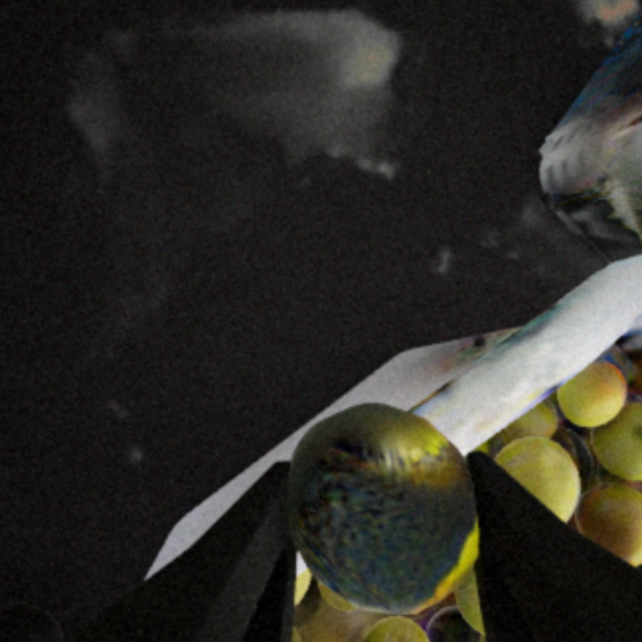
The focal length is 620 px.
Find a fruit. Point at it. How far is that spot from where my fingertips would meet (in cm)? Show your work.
Where the fingertips would meet: pixel (380, 483), depth ≈ 11.3 cm
Fruit: pixel (374, 473), depth ≈ 9.5 cm
Ahead = object depth - fingertip depth = 9.5 - 11.3 = -1.8 cm
Right of the fingertips ≈ -0.1 cm
Down from the fingertips ≈ -0.7 cm
Total distance = √(ahead² + right² + down²) = √((-1.8)² + (-0.1)² + (-0.7)²) = 1.9 cm
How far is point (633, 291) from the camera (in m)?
0.216
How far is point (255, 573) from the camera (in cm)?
8.0
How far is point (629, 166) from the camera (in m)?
0.358
